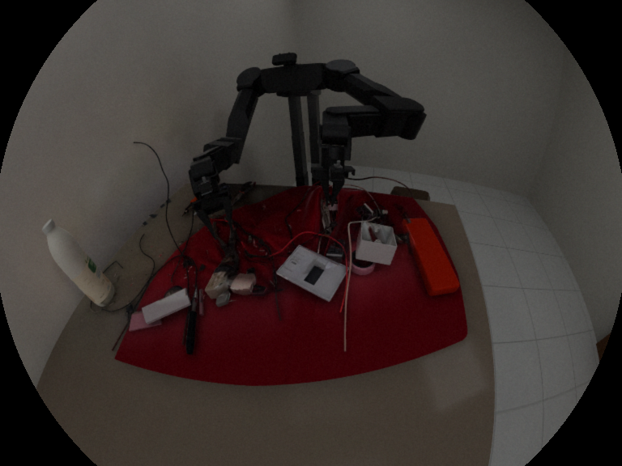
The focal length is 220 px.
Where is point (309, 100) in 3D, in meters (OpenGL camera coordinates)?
(-0.006, 0.617, -0.889)

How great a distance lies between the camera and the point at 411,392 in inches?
10.42

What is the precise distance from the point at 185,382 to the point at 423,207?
2.497 ft

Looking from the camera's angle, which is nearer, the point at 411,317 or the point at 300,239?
the point at 411,317

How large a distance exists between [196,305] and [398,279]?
1.439 feet

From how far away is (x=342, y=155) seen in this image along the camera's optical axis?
463 mm

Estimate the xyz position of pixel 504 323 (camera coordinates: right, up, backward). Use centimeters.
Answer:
(127.8, -59.8, -95.1)

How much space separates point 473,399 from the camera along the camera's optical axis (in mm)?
224

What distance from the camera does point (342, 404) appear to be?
0.267m

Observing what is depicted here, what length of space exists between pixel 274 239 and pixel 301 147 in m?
0.702

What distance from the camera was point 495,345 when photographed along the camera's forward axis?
868 millimetres

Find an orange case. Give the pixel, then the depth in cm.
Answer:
(440, 267), 41.7 cm

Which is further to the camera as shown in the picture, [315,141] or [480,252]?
[480,252]

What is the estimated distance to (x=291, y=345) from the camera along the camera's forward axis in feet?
1.156

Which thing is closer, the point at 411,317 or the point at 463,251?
the point at 411,317

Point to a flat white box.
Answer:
[168, 308]

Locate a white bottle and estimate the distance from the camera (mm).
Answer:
(84, 266), 331 mm

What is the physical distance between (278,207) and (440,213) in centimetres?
51.0

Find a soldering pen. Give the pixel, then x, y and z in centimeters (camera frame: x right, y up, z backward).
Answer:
[190, 324], at (-24.0, -18.3, -36.3)

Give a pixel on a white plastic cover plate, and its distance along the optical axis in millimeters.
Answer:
(329,284), 424 millimeters

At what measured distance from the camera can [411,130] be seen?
0.551 meters

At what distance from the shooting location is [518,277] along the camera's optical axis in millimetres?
1168
